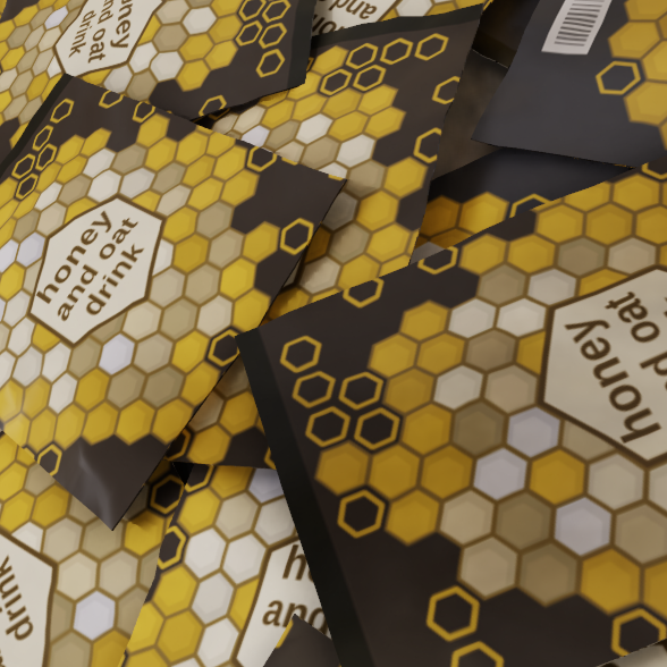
(1) From the viewpoint of this shot, is the packet at pixel [628, 396] under 40 centimetres away?
A) No B) Yes
Solution: B
(2) Is the surface at [166, 123] less than 60 centimetres out from the lens?
A) Yes B) No
Solution: A
(3) Give the depth of the surface at [422, 110] relative to the camera.
A) 19.7 centimetres B) 11.5 centimetres
Solution: A
(4) Looking from the camera, how much further away is the surface at [104, 162] than the surface at [564, 463]?
A) 14.4 centimetres B) 25.8 centimetres C) 4.5 centimetres D) 8.1 centimetres
Solution: D
(5) Report the depth value at the surface at [231, 380].
A) 10.9 centimetres B) 6.4 centimetres C) 31.6 centimetres D) 18.5 centimetres
Solution: D
(6) How far is the surface at [631, 220] from me, looking through this camera?
A) 8.2 centimetres B) 17.1 centimetres
Solution: B
(7) How far back from the lens is the surface at [320, 475]?
A) 56.8 centimetres B) 29.8 centimetres C) 15.6 centimetres
Solution: C
